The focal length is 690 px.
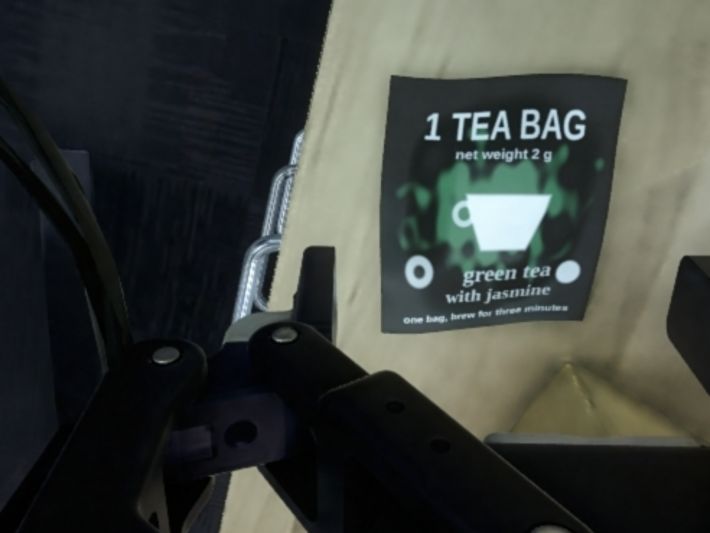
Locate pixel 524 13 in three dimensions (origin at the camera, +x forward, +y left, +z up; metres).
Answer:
(0.177, -0.044, 0.065)

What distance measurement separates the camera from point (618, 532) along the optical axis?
8.2 centimetres

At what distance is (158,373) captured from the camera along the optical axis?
10.6 cm

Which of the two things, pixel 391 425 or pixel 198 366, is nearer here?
pixel 391 425

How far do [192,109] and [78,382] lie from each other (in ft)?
1.529

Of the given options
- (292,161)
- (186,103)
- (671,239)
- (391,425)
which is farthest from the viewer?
(186,103)

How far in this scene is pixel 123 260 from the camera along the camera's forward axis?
1146mm

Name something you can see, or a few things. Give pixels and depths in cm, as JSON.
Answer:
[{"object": "dark tea packet", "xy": [523, 150], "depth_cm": 18.6}]

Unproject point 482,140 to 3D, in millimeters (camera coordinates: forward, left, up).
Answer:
(186, -35, 34)

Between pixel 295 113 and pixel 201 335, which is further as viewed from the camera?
pixel 201 335

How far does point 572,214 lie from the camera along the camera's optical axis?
193 mm

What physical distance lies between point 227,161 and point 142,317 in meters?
0.312

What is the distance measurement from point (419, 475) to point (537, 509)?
13 mm

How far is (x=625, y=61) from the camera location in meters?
0.180

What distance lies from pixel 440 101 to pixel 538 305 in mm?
67

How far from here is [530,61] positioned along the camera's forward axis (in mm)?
181

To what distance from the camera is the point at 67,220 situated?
0.346 ft

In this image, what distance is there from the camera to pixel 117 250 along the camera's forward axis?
1.140 meters
